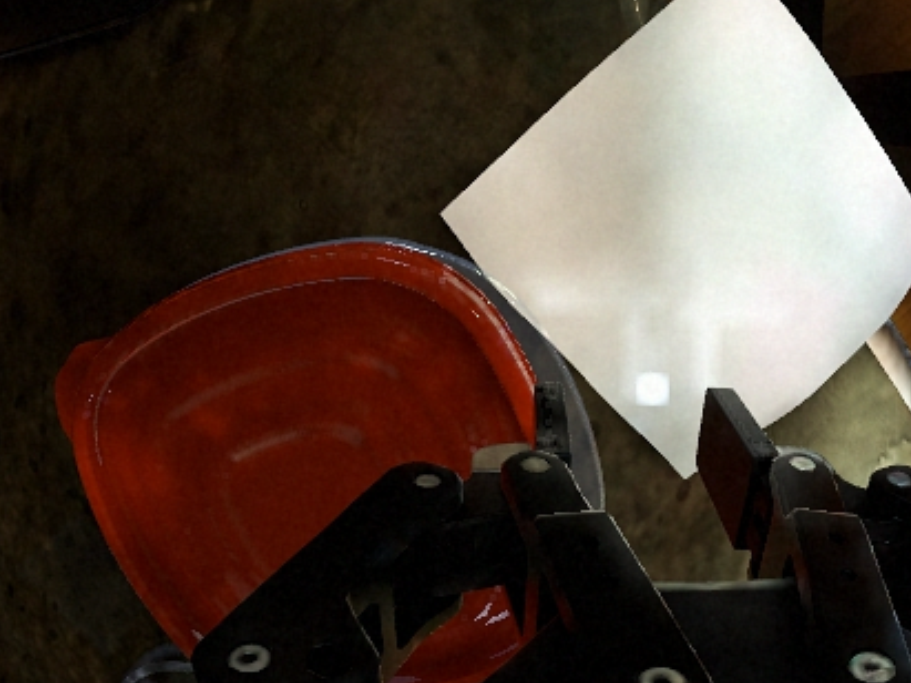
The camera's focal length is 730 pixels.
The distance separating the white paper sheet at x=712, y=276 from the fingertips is 12.4 cm.
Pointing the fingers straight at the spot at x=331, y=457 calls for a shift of 8.3 cm to the left and 3.1 cm down.
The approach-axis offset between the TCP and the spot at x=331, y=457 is 3.5 cm.
